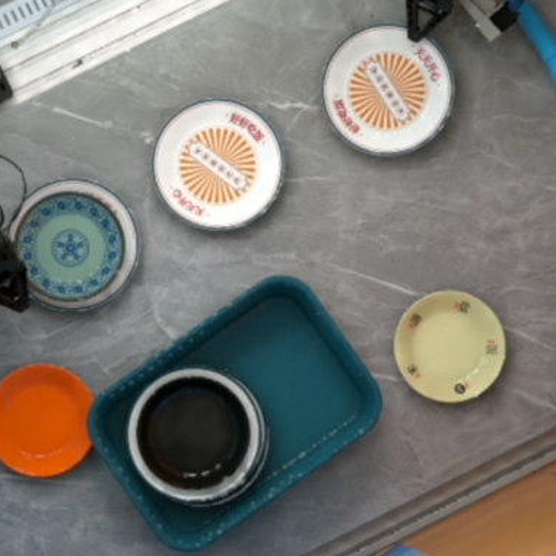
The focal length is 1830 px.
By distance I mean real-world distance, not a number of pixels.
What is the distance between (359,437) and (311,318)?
0.177m

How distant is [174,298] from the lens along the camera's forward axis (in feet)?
7.986

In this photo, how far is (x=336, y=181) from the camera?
2456mm

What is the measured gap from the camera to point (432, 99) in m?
2.450

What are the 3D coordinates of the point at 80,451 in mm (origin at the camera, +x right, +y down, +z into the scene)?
(-258, 228, 2391)

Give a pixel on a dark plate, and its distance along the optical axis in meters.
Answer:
[207, 442], 2.380 meters

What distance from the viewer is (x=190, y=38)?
2.465 meters

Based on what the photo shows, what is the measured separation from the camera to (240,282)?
243.9 centimetres

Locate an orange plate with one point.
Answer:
(38,404)

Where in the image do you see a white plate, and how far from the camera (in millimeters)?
(384, 73), 2458 millimeters

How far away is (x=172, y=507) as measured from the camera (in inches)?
94.78

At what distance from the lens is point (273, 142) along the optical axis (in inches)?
95.93

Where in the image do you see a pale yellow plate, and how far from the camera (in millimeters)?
(437, 345), 2436 millimeters

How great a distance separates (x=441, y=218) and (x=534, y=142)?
16.4cm

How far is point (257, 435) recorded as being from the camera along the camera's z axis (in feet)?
7.800

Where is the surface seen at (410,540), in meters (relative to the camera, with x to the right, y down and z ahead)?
(0.173, 0.341, 2.373)

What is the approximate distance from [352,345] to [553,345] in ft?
0.884

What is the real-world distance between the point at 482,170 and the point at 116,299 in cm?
52.1

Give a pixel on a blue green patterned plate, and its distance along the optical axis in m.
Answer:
(54,245), 2.420 m
